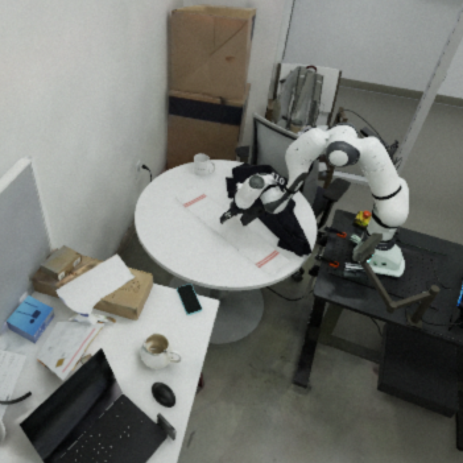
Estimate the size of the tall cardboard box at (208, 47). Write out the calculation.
Actual size ≈ 59.1 cm
Opposite edges: (202, 94), (214, 5)
Size in pixels = √((214 - 202)² + (94 - 5)²) = 90 px
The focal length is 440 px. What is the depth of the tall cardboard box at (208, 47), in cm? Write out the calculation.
Depth = focal length · actual size / size in pixels = 440 · 59.1 / 90 = 288.9 cm
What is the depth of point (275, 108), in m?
3.153
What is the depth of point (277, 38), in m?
3.109
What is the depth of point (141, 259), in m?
2.935
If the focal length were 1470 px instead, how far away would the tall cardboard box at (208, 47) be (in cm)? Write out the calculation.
Depth = focal length · actual size / size in pixels = 1470 · 59.1 / 90 = 965.3 cm
